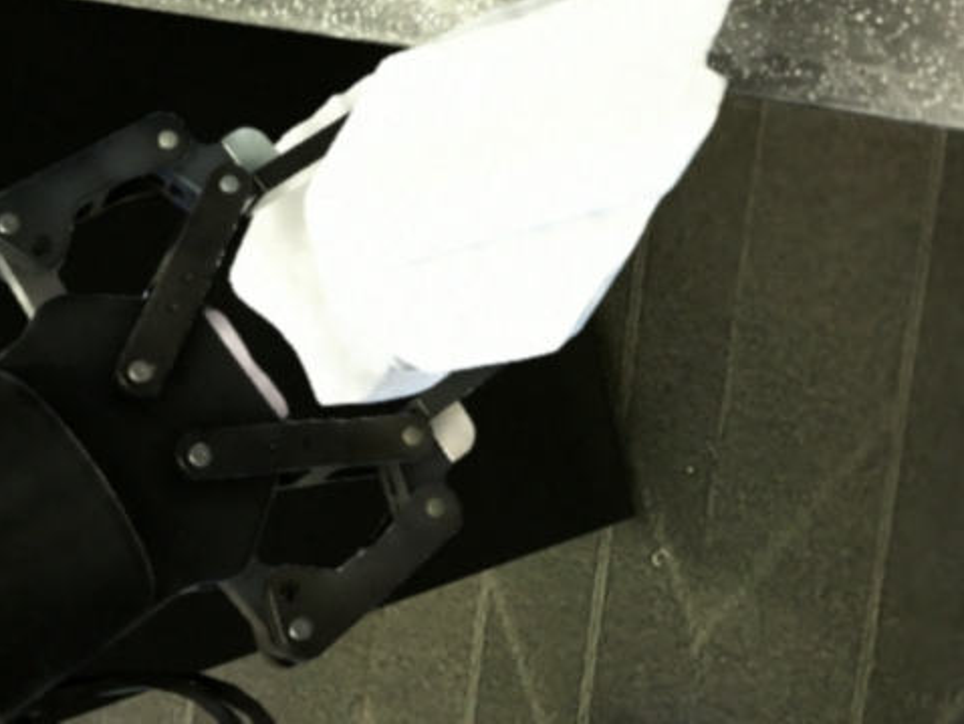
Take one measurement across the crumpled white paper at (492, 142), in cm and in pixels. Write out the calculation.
Real size ~ 8.4 cm
Endpoints: (443, 34), (578, 330)
Apparent size = sqrt((578 - 443)**2 + (330 - 34)**2) = 325 px
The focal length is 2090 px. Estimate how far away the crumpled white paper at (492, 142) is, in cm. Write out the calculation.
Distance = focal length * real size / apparent size = 2090 * 8.4 / 325 = 54.0 cm
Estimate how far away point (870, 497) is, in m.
1.541
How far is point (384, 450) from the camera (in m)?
0.535
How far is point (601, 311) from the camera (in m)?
1.667
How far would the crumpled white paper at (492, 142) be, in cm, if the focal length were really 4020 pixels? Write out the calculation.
Distance = focal length * real size / apparent size = 4020 * 8.4 / 325 = 103.9 cm
